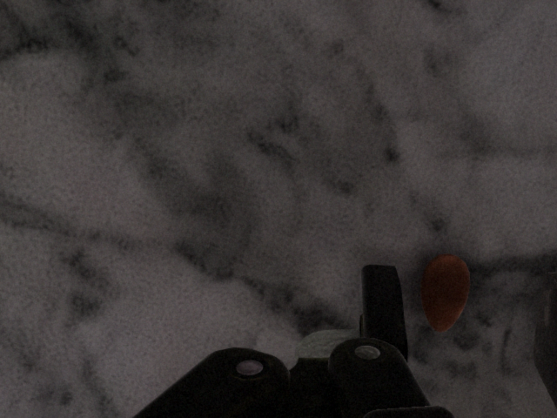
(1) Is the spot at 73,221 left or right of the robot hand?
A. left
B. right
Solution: A
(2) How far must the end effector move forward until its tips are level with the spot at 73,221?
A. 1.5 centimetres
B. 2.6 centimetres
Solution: A
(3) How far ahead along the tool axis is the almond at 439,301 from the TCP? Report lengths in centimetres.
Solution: 0.6 centimetres
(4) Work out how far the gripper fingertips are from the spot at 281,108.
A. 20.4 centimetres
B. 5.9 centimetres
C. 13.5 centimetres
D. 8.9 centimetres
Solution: B
